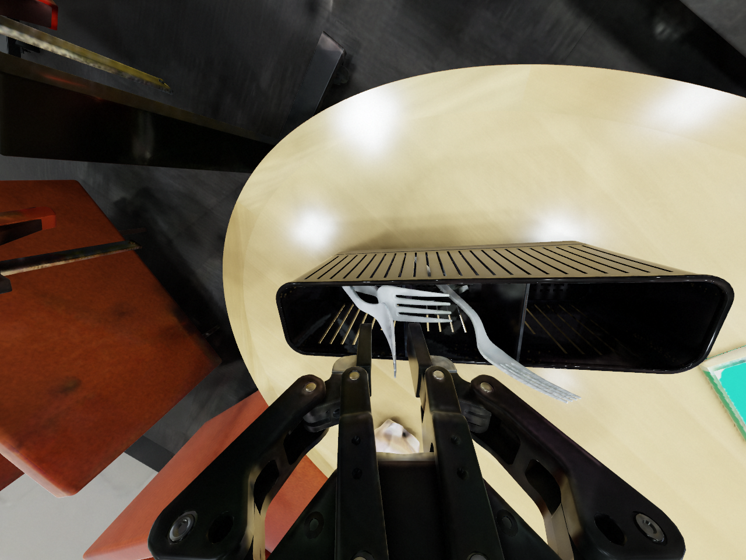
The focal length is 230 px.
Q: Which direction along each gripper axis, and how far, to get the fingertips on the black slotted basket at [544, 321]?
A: Right by 0.133m, down by 0.019m, forward by 0.042m.
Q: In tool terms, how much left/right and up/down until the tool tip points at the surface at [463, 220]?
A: Right by 0.079m, up by 0.051m.
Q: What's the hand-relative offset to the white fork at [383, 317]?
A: Left by 0.003m, up by 0.000m, forward by 0.020m.
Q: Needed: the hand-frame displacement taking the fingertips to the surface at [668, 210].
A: Right by 0.242m, up by 0.065m, forward by 0.085m.
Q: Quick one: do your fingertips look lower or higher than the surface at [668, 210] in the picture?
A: Lower.
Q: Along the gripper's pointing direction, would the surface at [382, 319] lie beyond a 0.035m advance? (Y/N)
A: N.
